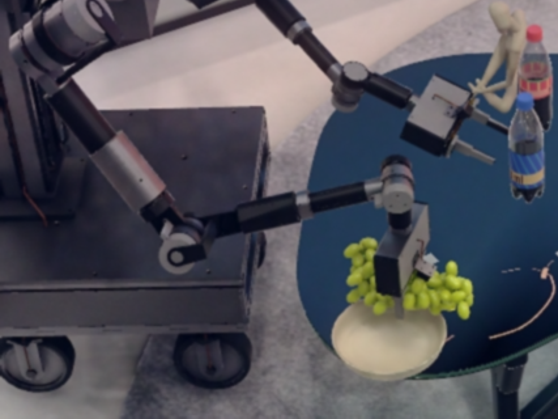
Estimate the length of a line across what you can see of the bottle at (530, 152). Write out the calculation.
Actual size ≈ 6.1 cm
Endpoints: (509, 153), (543, 152)
Apparent size = √((543 − 509)² + (153 − 152)²) = 34 px
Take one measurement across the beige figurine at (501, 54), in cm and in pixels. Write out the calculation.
Actual size ≈ 19.1 cm
Endpoints: (488, 103), (514, 10)
Apparent size = √((514 − 488)² + (103 − 10)²) = 97 px
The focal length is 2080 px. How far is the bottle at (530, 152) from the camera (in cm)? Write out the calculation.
Depth = focal length × actual size ÷ apparent size = 2080 × 6.1 ÷ 34 = 373.2 cm
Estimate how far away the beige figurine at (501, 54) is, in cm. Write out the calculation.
Depth = focal length × actual size ÷ apparent size = 2080 × 19.1 ÷ 97 = 409.6 cm
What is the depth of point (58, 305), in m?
3.82
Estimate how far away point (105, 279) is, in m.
3.78
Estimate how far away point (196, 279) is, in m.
3.77
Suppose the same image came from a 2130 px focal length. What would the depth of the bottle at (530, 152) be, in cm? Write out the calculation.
Depth = focal length × actual size ÷ apparent size = 2130 × 6.1 ÷ 34 = 382.1 cm
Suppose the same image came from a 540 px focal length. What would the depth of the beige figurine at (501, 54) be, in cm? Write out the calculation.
Depth = focal length × actual size ÷ apparent size = 540 × 19.1 ÷ 97 = 106.3 cm
